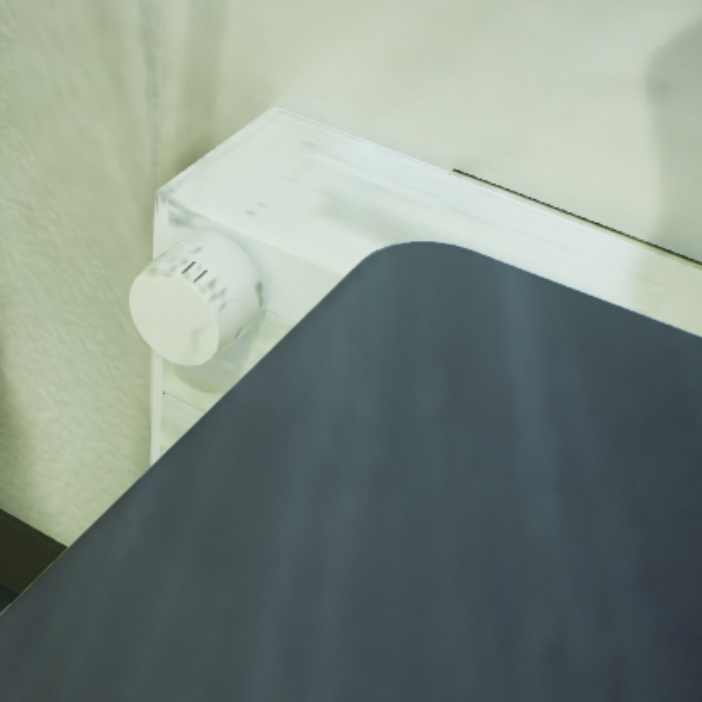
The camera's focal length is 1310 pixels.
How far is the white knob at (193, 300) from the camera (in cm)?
69.4
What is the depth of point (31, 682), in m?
0.300
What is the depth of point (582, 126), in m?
0.675
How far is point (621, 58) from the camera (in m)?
0.644
